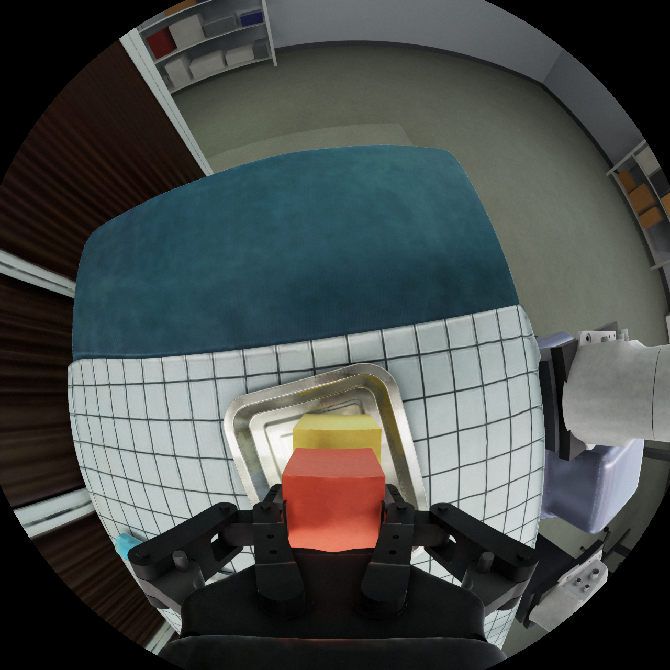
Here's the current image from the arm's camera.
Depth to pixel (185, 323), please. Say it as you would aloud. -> two hundred seventy-two millimetres
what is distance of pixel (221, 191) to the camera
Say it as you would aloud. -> three hundred millimetres
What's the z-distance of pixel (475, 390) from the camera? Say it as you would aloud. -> two hundred fifty-five millimetres
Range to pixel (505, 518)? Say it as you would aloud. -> two hundred twenty-four millimetres
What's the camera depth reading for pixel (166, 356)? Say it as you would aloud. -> two hundred sixty-six millimetres
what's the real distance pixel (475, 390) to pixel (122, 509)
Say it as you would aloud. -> five hundred forty-three millimetres
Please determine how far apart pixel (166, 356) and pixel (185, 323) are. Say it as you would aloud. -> forty-nine millimetres
